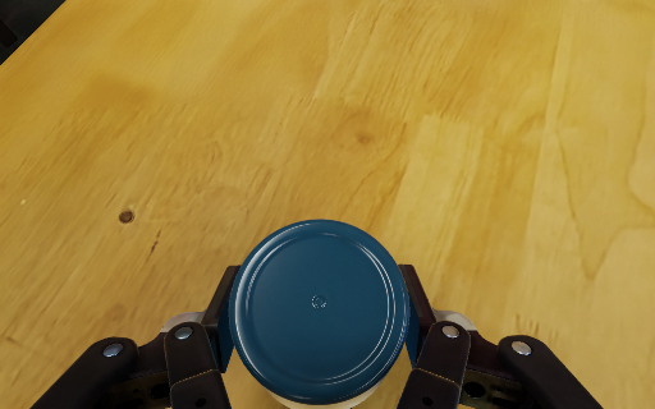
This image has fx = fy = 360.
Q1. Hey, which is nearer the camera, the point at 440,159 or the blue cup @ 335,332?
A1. blue cup @ 335,332

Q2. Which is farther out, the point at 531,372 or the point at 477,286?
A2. point at 477,286

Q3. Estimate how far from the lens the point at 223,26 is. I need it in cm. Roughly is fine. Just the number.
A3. 27

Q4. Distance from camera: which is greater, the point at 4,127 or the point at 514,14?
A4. point at 514,14

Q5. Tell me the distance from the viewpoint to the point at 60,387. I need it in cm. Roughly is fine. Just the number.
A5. 9

